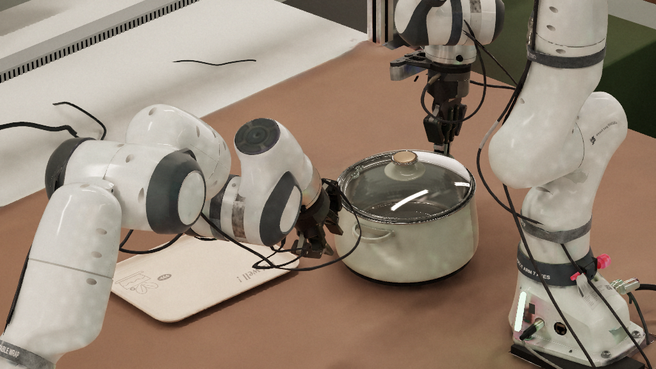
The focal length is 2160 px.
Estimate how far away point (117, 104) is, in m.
4.351
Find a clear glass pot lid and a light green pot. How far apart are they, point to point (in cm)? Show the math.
Clear glass pot lid: pixel (422, 192), depth ≈ 363.6 cm
Light green pot: pixel (392, 264), depth ≈ 363.6 cm
Difference in the image plane ≈ 13.1 cm
Depth difference = 363.6 - 363.6 = 0.0 cm
Total distance = √(difference in the image plane² + depth difference²) = √(13.1² + 0.0²) = 13.1 cm
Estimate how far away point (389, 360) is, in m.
3.478
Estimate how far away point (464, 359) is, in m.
3.479
